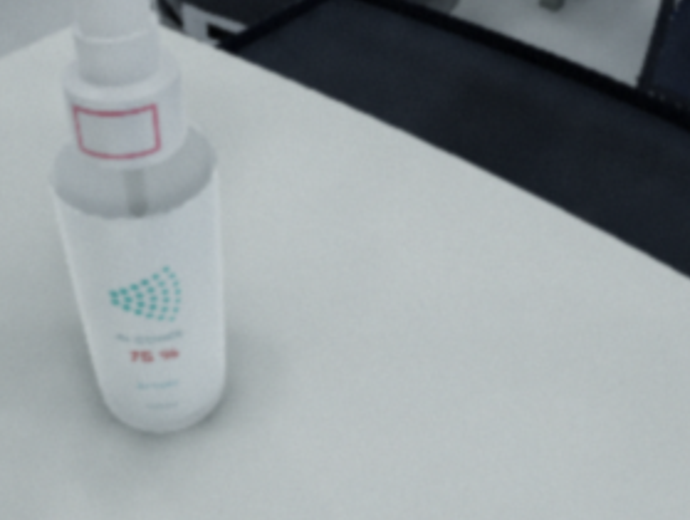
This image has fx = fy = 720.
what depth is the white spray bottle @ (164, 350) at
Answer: 17.8 cm.
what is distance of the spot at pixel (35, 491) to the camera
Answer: 18.6 cm.
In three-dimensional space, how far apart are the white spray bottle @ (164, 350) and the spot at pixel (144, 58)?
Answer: 7.7 cm.
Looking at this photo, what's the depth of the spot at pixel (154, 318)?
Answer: 16.9 cm.
